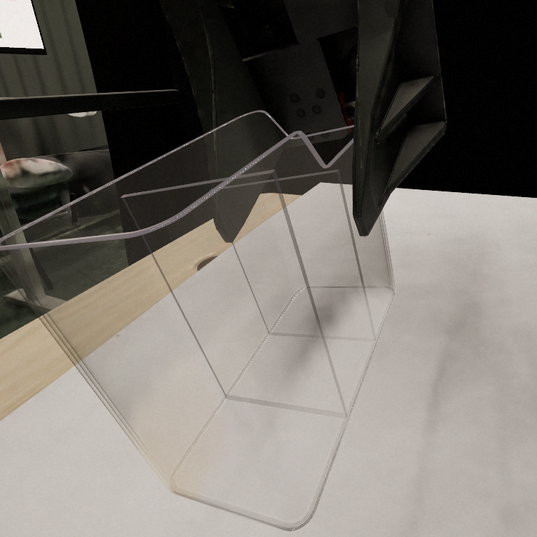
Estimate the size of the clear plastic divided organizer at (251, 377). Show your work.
Actual span ≈ 12.4 cm
Opposite edges: (156, 158), (324, 488)
Apparent span = √((324 - 156)² + (488 - 158)²) = 370 px
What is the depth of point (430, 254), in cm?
34.1
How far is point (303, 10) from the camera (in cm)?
17.2
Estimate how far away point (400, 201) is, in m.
0.48
